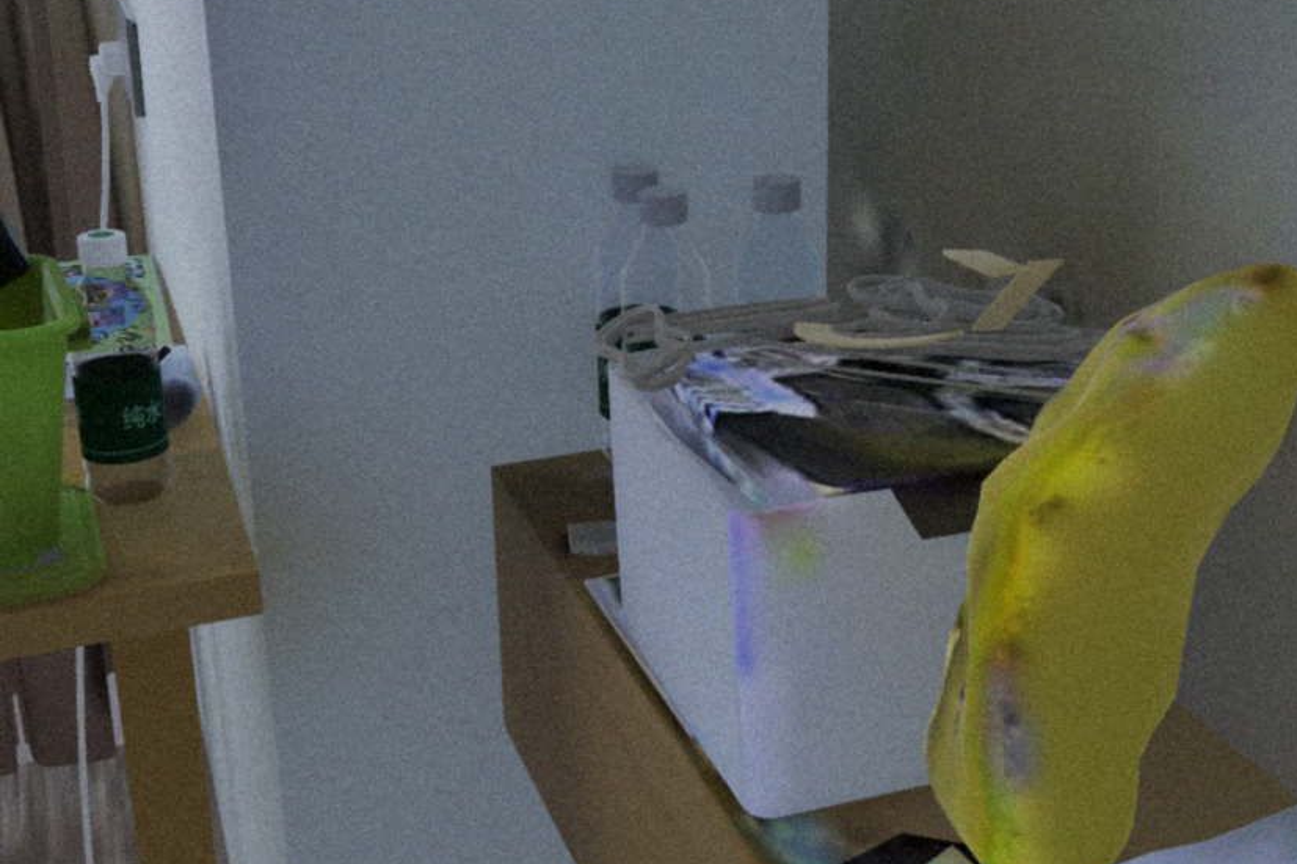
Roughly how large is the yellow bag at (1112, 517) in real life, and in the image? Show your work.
Actual span ≈ 24.2 cm
Edge pixels: (976, 859), (1208, 277)
Span in pixels = √((1208 - 976)² + (859 - 277)²) = 627 px
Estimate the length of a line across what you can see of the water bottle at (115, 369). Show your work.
Actual span ≈ 16.3 cm
Edge pixels: (103, 268), (132, 504)
Span in pixels = √((132 - 103)² + (504 - 268)²) = 238 px
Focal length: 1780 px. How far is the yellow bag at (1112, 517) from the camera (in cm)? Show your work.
Depth = focal length · actual span / span in pixels = 1780 · 24.2 / 627 = 68.7 cm
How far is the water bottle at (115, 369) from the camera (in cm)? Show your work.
Depth = focal length · actual span / span in pixels = 1780 · 16.3 / 238 = 121.9 cm
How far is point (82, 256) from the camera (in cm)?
117.2
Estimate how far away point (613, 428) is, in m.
0.93
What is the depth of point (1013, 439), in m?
0.83
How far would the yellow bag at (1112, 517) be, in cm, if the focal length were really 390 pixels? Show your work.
Depth = focal length · actual span / span in pixels = 390 · 24.2 / 627 = 15.1 cm
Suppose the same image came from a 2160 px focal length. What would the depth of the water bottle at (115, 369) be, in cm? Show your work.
Depth = focal length · actual span / span in pixels = 2160 · 16.3 / 238 = 147.9 cm
